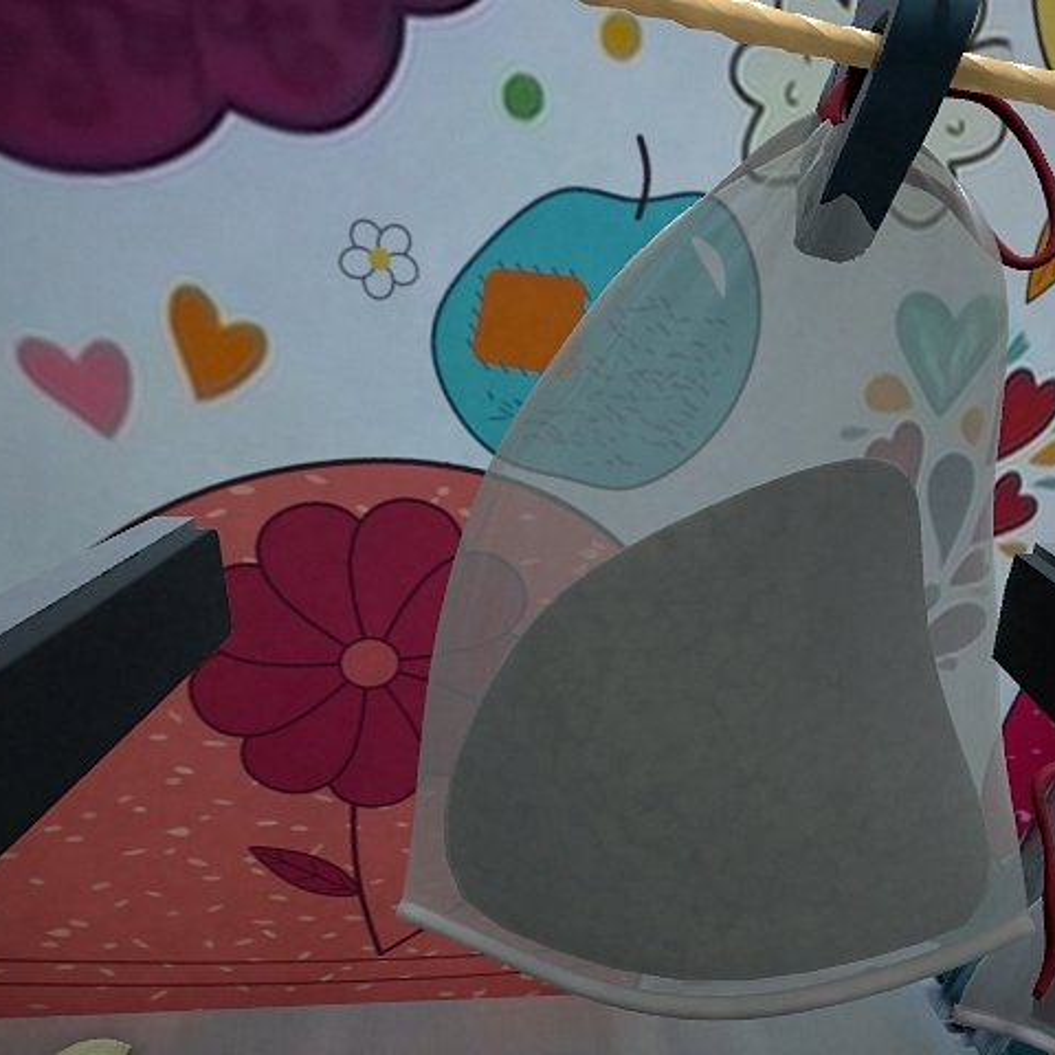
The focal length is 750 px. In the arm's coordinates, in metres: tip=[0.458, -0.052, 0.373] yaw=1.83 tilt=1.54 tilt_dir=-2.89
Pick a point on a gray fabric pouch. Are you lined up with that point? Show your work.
Gray fabric pouch: pixel (706, 583)
Spot straight below the gripper: below the picture
Error right in the picture ≈ 0.016 m
Error up in the picture ≈ 0.024 m
Picture right, in the arm's axes = (cos(yaw), sin(yaw)) = (cos(1.83), sin(1.83)) = (-0.256, 0.967)
Picture up, in the arm's axes = (-sin(yaw), cos(yaw)) = (-0.967, -0.256)
Move = error right · picture right + error up · picture up = 0.016 · (-0.256, 0.967) + 0.024 · (-0.967, -0.256) = (-0.027, 0.009) m
Goal = tip + move = (0.458, -0.052) + (-0.027, 0.009) = (0.431, -0.043) m
Distance to move = √((-0.027)² + 0.009²) = 0.028 m
Lined up (within 0.02 m)? 0.028 ≥ 0.02, so no
